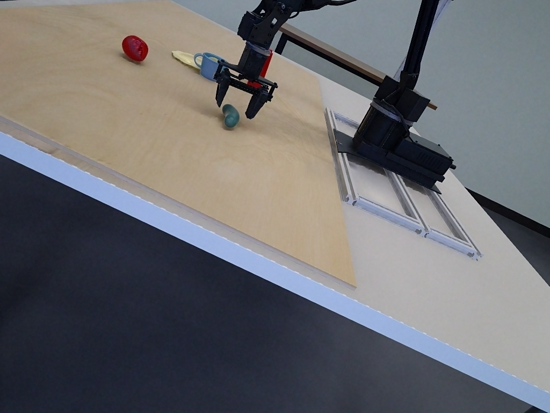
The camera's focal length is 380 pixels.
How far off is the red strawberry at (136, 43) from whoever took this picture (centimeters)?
64.8 cm
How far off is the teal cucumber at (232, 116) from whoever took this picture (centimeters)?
58.4 cm
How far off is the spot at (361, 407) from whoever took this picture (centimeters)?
120.3 cm
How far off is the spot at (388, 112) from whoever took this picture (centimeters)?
71.8 cm
